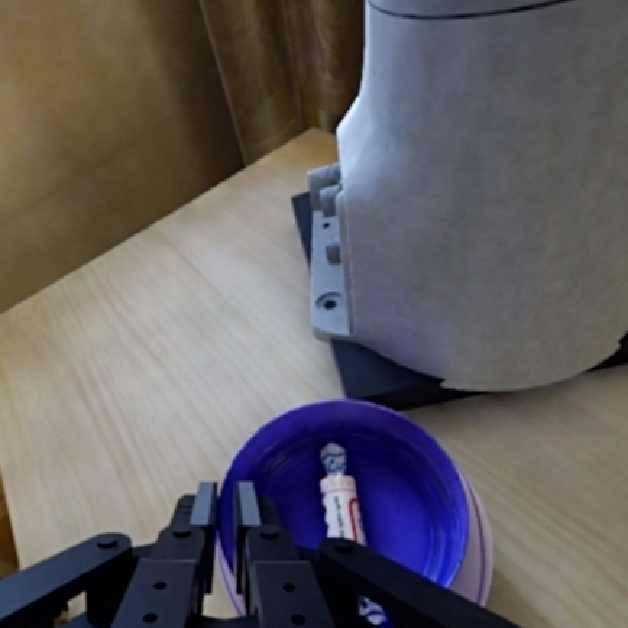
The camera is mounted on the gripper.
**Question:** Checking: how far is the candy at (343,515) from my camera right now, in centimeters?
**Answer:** around 15 cm

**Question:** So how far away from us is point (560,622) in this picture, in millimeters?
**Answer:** around 158 mm

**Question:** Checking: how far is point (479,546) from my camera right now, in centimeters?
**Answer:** around 13 cm

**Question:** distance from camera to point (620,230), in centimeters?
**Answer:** around 18 cm

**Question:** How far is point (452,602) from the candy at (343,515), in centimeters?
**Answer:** around 7 cm

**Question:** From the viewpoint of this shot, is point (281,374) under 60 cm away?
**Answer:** yes

